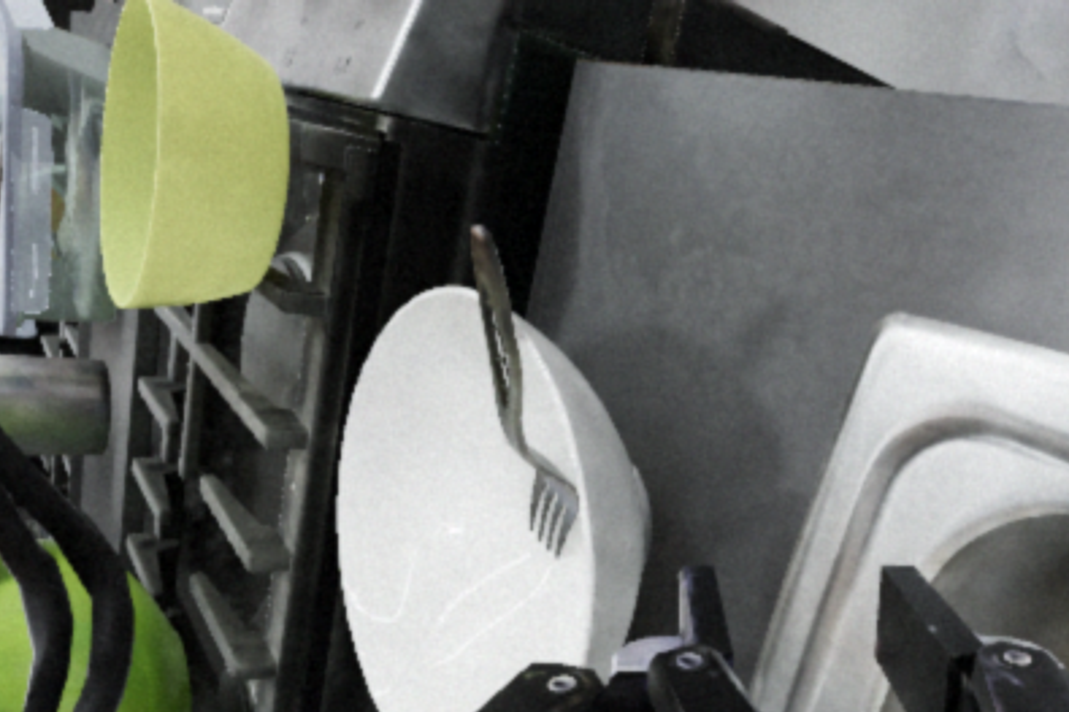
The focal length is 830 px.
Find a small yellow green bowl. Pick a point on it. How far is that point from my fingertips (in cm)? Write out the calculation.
Where the fingertips would meet: at (794, 609), depth: about 16.9 cm
Small yellow green bowl: at (201, 215), depth: about 29.2 cm
Forward = object depth - fingertip depth = 29.2 - 16.9 = 12.3 cm
Right of the fingertips: about -18.9 cm
Down from the fingertips: about -11.3 cm
Total distance = sqrt(forward^2 + right^2 + down^2) = sqrt(12.3^2 + (-18.9)^2 + (-11.3)^2) = 25.2 cm
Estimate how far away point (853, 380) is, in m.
0.251
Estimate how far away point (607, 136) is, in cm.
33.9
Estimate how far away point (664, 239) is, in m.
0.315
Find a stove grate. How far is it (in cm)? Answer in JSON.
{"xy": [323, 385], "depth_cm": 34.6}
